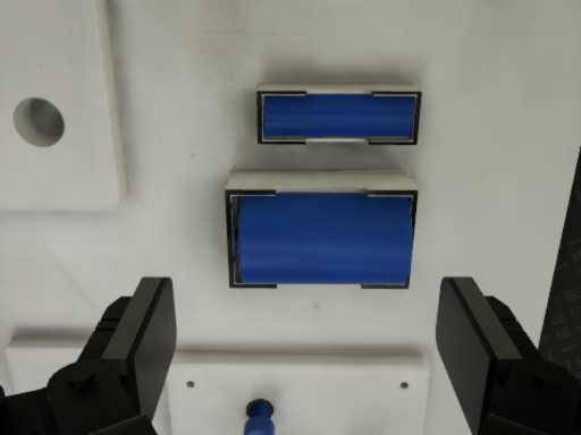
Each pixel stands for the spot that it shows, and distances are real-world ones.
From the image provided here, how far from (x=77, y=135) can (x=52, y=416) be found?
0.11 m

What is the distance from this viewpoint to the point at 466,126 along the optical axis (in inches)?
8.09

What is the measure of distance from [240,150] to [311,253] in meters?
0.05

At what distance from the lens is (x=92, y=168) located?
0.20m

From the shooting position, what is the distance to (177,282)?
9.13 inches

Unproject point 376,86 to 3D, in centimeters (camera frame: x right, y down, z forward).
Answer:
(2.9, -4.5, 19.5)

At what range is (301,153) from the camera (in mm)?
210

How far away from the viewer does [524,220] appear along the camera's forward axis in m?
0.22

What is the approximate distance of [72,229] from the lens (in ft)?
0.73

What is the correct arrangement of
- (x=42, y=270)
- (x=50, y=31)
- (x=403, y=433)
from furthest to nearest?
(x=403, y=433) → (x=42, y=270) → (x=50, y=31)

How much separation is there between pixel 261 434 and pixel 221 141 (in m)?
0.12

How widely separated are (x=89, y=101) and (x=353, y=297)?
12.5 centimetres

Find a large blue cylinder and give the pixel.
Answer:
(308, 231)

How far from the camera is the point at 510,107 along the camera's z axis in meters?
0.20

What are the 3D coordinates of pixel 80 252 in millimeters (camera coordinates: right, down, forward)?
(-83, 14, 227)

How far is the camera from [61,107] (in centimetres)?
19.0

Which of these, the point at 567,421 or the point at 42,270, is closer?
the point at 567,421

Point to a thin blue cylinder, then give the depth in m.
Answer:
(318,120), 0.190 m

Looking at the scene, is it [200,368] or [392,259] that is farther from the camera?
[200,368]
